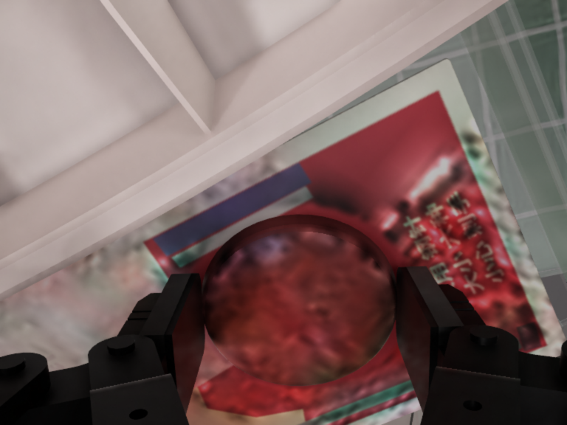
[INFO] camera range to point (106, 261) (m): 0.154
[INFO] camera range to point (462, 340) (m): 0.109
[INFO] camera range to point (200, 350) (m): 0.150
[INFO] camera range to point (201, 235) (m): 0.150
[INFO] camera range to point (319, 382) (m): 0.163
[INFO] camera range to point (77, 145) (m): 0.120
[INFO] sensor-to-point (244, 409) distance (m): 0.177
